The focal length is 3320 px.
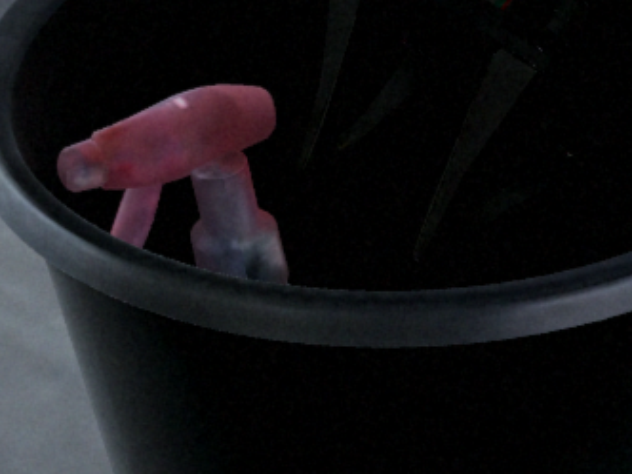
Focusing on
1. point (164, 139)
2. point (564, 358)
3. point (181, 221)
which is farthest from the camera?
point (181, 221)

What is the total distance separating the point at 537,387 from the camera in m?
1.038

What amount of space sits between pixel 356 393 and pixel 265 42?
0.248m

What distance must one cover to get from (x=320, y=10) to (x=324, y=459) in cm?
24.7

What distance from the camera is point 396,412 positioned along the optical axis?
3.411ft

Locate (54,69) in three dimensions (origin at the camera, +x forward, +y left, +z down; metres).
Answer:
(1.174, 0.093, -0.059)

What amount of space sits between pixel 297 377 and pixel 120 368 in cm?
8.0

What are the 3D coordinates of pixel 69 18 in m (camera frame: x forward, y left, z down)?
(1.182, 0.088, -0.078)

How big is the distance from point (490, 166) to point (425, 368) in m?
0.101

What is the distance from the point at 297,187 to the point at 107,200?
0.095 m

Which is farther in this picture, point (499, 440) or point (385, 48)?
point (385, 48)

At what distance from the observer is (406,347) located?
1020 mm

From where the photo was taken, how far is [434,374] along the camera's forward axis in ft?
3.372

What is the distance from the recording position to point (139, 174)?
3.641 feet

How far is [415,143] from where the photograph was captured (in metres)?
1.280

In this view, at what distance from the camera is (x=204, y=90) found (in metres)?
1.125

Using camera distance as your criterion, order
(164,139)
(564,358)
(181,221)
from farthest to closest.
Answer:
(181,221)
(164,139)
(564,358)

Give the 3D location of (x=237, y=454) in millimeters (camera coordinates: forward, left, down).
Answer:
(1076, 26, 70)

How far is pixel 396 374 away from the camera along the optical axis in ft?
3.374

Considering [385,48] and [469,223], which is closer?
[469,223]

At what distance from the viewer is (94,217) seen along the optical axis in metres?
1.205

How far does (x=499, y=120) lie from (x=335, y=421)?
0.117m

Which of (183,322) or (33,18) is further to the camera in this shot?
(33,18)
